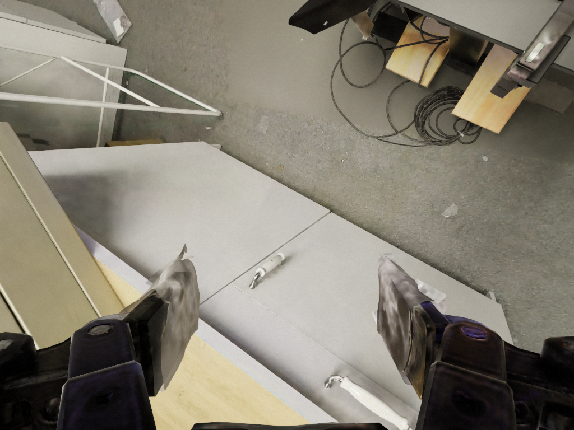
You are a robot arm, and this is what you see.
Tell me the distance from the camera to the point at (350,239). I need it in inches.

40.4

What distance is the clear bag at (117,19) from the camera at, in inches?

60.4

The point at (88,75) from the clear bag at (117,19), distance, in inches?

12.5

How far off is the point at (88,75) from whoever took this picture, in inches?

57.8

What distance separates the point at (24,329) from the point at (108,265), in inches?

5.3

The point at (467,2) farther than the point at (571,337) by, in inches?

10.6

Camera distance of the point at (24,329), in inches?

16.5

